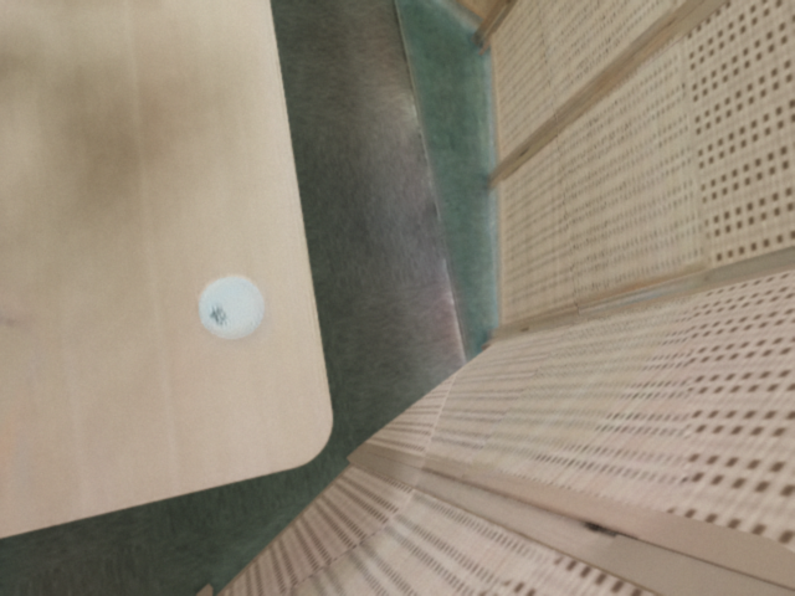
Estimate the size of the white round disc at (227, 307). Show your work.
Real size ≈ 7.3 cm
Endpoints: (198, 307), (264, 307)
Size in pixels = 264 - 198 = 66 px
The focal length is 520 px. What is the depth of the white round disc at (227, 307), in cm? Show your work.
Distance = focal length * real size / size in pixels = 520 * 7.3 / 66 = 57.5 cm
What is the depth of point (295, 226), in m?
0.652
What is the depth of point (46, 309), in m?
0.553
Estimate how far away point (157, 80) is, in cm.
63.7
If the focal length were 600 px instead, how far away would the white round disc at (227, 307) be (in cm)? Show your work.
Distance = focal length * real size / size in pixels = 600 * 7.3 / 66 = 66.4 cm
